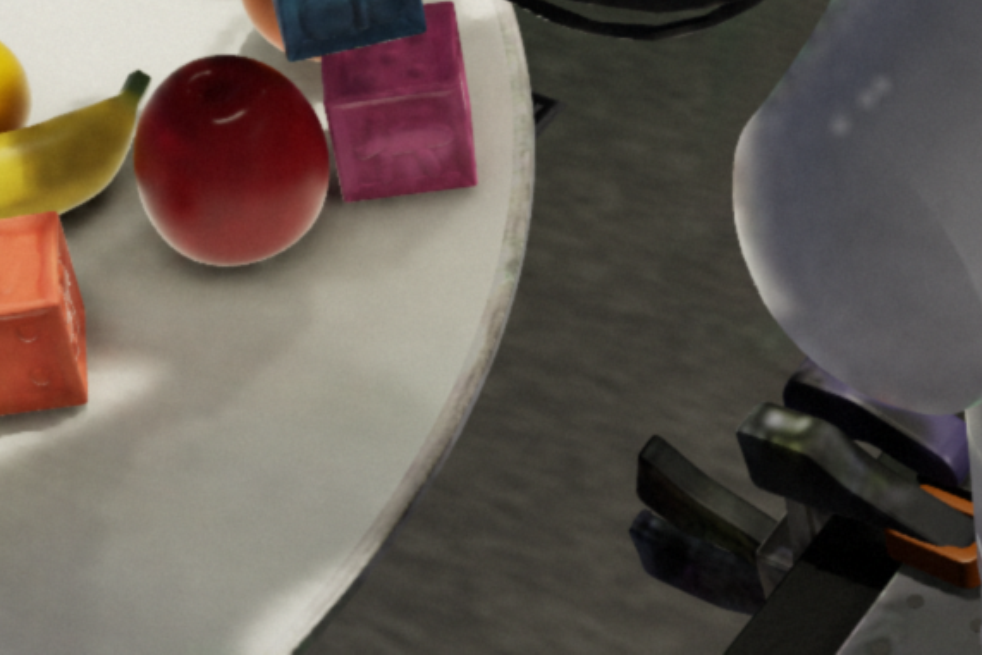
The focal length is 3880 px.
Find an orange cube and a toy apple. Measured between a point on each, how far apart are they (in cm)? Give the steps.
Orange cube: pixel (19, 318), depth ≈ 144.1 cm
Toy apple: pixel (198, 169), depth ≈ 147.5 cm
Offset in the image plane ≈ 8.5 cm
Depth offset = 147.5 - 144.1 = 3.4 cm
Straight-line distance = √(offset in the image plane² + depth offset²) = √(8.5² + 3.4²) = 9.2 cm
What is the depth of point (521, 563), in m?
2.821
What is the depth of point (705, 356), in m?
2.957
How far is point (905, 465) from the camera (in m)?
1.419
